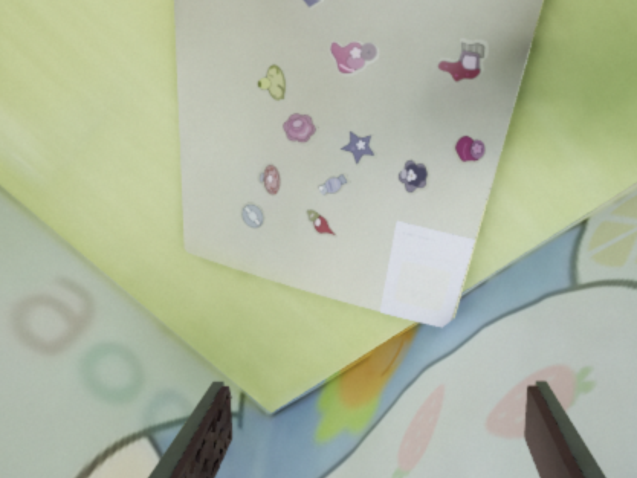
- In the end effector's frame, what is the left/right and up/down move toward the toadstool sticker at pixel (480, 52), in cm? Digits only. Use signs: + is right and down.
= [6.3, -12.7]
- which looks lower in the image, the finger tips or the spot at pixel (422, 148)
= the finger tips
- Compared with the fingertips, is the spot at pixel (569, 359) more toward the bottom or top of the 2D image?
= top
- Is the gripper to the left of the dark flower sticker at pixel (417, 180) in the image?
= yes
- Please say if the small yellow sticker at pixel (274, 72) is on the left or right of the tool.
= left
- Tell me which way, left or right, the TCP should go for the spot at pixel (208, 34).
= left
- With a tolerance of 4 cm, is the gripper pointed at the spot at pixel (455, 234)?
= no
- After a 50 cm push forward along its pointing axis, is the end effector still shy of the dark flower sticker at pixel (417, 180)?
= no
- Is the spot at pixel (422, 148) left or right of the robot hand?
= right
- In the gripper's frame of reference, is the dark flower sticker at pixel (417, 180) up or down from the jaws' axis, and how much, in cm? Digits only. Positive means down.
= -3.6
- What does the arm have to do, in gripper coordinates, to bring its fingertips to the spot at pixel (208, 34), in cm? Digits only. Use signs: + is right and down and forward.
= [-12.7, -14.2, 22.5]
